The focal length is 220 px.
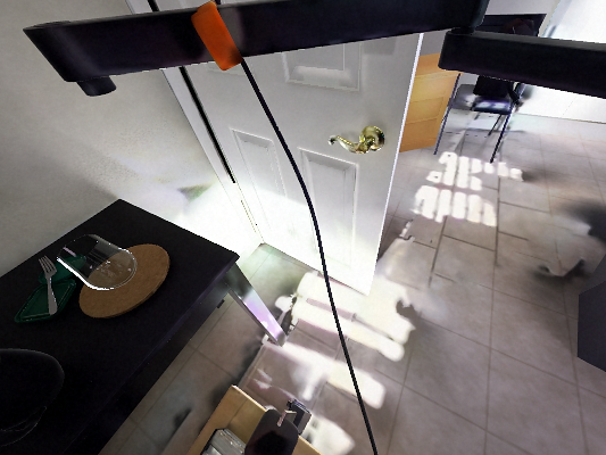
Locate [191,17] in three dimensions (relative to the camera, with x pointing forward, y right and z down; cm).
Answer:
(12.7, -5.7, -11.2)

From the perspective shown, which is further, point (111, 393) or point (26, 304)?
point (26, 304)

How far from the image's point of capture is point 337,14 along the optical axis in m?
0.133

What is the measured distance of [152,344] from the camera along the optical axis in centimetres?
45.5

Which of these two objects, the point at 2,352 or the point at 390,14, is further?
the point at 2,352

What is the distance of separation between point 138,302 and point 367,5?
23.87 inches

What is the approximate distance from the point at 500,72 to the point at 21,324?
87.1 centimetres

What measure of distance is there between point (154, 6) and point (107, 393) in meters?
0.946

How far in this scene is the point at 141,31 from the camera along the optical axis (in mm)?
129

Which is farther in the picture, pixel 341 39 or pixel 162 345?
pixel 162 345

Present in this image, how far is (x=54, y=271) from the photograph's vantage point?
0.601 metres

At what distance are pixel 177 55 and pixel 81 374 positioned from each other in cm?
56.7

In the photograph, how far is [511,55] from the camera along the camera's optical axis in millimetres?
135

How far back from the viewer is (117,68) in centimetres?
14.0

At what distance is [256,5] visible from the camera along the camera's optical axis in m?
0.127

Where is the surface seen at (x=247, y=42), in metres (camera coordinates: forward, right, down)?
(0.138, -0.031, -0.110)

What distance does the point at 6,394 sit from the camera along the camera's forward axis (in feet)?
1.175
